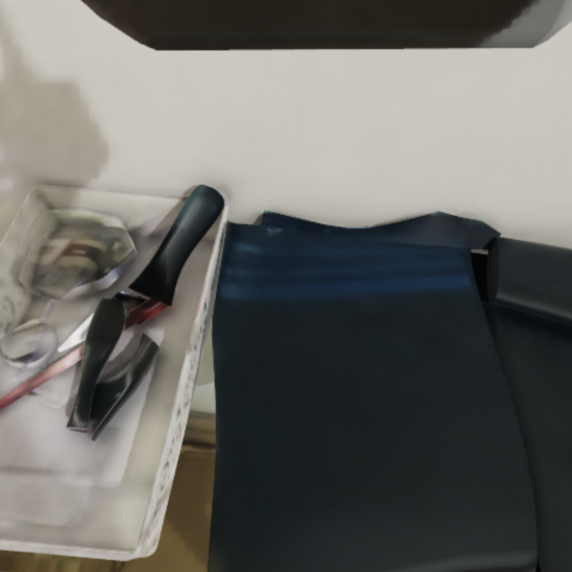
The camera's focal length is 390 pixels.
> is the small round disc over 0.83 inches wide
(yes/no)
Yes
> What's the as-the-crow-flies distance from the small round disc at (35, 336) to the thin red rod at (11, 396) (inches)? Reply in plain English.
1.9 inches
